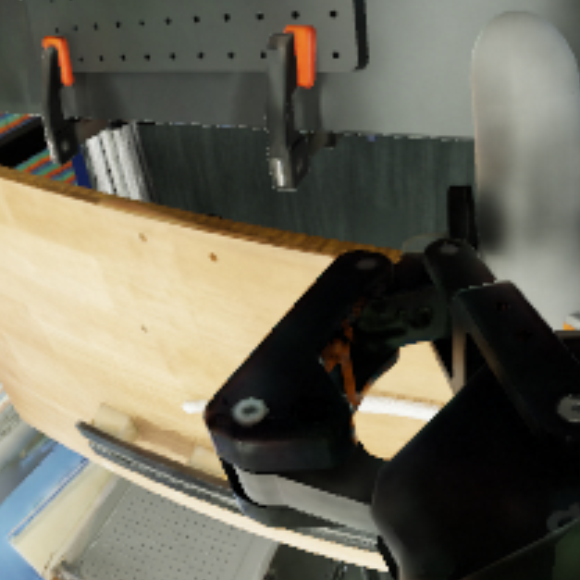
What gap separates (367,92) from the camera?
325mm

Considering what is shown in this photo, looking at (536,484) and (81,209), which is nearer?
(536,484)

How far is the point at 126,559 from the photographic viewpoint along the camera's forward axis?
1.38 m

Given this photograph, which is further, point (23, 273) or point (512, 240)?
point (23, 273)

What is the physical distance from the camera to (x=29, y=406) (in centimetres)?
100.7

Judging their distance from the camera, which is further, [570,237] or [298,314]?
[570,237]

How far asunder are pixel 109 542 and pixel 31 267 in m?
1.07

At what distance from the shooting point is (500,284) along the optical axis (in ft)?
0.32

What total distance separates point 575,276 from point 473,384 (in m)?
0.08

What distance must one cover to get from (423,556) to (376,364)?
64 mm

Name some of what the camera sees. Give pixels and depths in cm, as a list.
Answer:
- long black rail (212, 484): 65.3 cm

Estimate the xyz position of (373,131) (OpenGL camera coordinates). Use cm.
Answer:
(5.3, 10.1, -34.0)

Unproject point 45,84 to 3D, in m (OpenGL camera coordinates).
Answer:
(-0.209, 0.148, -0.405)

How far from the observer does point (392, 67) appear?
1.009 ft

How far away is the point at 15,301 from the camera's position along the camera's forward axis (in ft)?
2.45

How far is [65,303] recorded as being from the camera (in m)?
0.67

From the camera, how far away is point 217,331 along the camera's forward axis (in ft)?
1.79

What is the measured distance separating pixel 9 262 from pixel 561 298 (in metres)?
0.71
